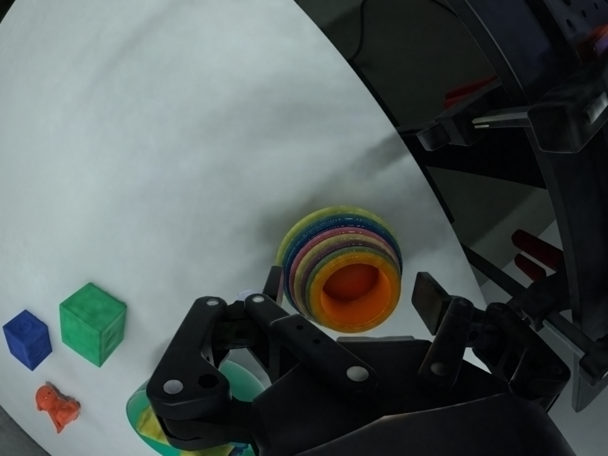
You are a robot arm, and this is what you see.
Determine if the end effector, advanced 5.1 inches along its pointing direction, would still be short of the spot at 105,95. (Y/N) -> N.
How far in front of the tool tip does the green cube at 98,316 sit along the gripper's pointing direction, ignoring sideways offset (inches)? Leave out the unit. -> 0.9
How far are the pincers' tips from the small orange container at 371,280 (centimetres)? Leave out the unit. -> 1.9
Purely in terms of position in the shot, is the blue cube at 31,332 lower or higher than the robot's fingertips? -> Lower.
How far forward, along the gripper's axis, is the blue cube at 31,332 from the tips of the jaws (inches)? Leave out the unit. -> 1.2
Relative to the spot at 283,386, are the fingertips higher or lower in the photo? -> Higher.
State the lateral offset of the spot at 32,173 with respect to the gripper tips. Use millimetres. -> 332 to the left
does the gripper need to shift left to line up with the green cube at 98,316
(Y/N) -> Y.
